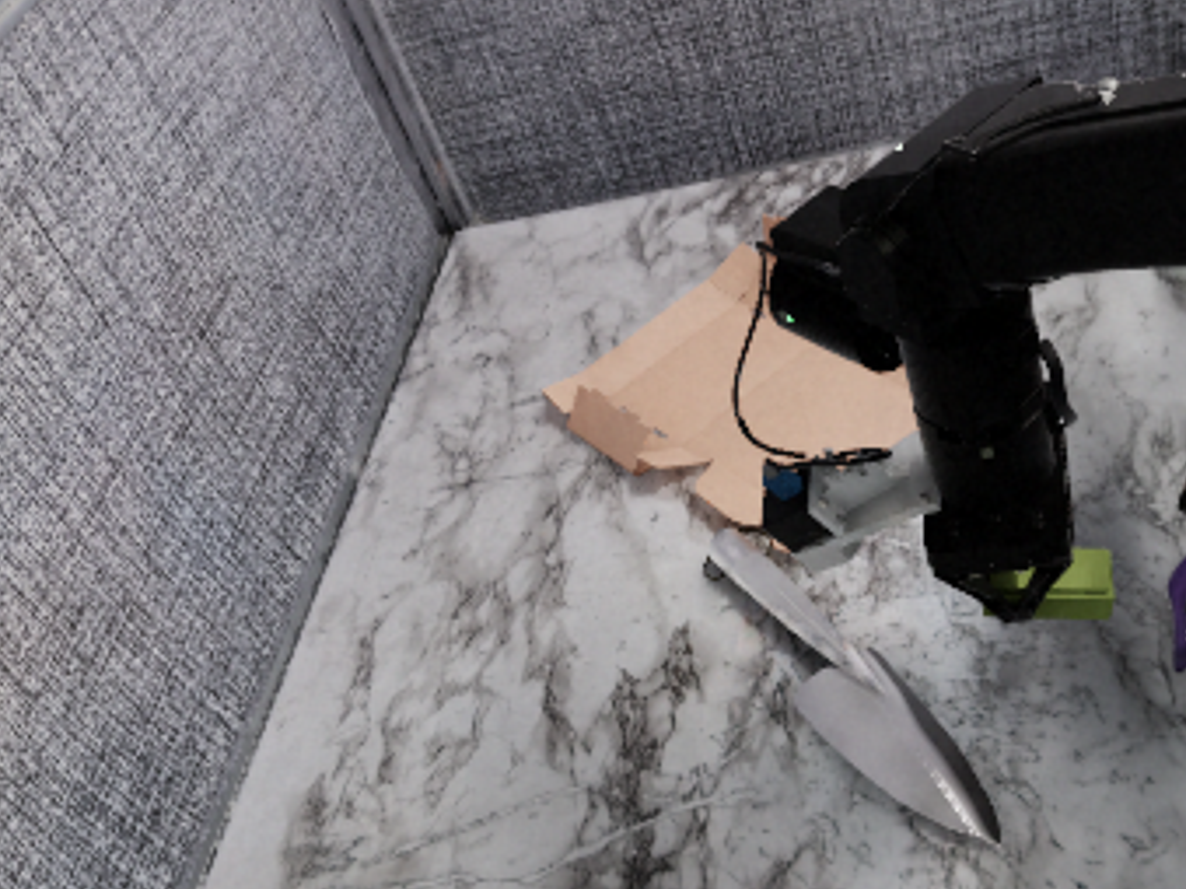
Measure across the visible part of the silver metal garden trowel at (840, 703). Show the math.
True span ≈ 6.2 cm
Endpoints: (815, 728), (886, 661)
Span in pixels = √((886 − 815)² + (728 − 661)²) = 98 px
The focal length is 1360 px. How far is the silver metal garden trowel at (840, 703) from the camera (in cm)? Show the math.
Depth = focal length × true span / span in pixels = 1360 × 6.2 / 98 = 86.0 cm
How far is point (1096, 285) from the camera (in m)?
1.027
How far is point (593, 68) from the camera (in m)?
1.313
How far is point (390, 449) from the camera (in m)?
1.184
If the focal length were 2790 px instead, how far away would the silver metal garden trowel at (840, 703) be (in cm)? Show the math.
Depth = focal length × true span / span in pixels = 2790 × 6.2 / 98 = 176.5 cm
